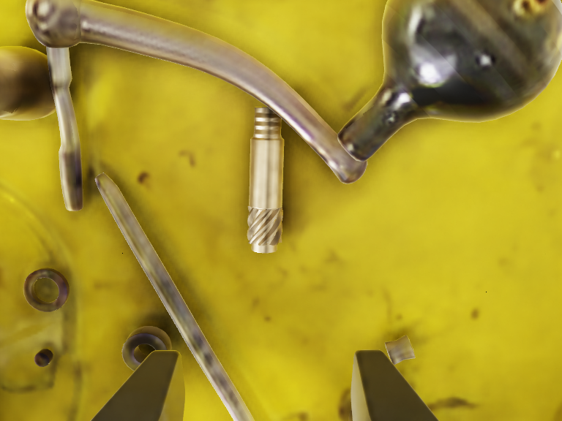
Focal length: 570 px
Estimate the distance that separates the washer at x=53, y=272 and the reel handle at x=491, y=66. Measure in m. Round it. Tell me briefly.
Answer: Around 0.11 meters.
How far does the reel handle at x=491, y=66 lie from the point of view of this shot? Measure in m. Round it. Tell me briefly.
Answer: Looks like 0.10 meters.
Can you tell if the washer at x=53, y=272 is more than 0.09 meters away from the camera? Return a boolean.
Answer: True
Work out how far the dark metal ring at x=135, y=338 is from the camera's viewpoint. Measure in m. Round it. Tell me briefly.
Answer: Its depth is about 0.14 meters.
